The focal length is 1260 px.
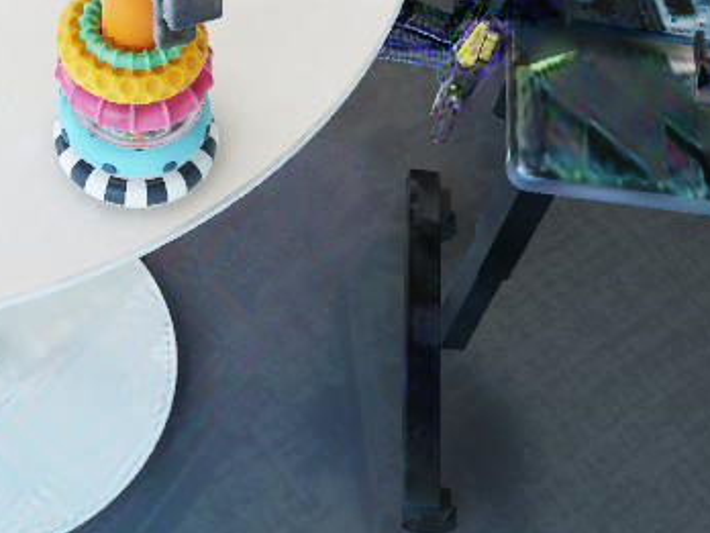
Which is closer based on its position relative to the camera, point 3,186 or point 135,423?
point 3,186

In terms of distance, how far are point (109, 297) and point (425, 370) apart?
51.0 centimetres

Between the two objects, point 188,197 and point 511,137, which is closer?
point 188,197

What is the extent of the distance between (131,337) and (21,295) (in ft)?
3.76

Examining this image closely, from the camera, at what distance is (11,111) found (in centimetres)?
84.7

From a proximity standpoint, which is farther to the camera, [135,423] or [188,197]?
[135,423]

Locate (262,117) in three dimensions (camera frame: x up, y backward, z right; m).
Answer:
(0.104, -0.877, -0.065)

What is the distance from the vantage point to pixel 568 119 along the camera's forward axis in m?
0.99

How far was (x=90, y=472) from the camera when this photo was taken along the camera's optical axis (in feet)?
5.92

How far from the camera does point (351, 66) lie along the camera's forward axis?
2.991 ft

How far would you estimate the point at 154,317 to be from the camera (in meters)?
1.94

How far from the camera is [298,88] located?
0.89 metres

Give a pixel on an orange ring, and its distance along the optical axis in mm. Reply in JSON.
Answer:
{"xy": [162, 78], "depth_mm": 728}

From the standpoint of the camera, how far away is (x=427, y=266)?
6.216ft

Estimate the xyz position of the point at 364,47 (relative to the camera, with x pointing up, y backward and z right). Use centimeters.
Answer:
(16.0, -92.2, 0.7)

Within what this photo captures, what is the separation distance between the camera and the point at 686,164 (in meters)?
0.98

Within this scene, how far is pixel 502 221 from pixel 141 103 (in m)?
0.84

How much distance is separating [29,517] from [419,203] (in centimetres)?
73.7
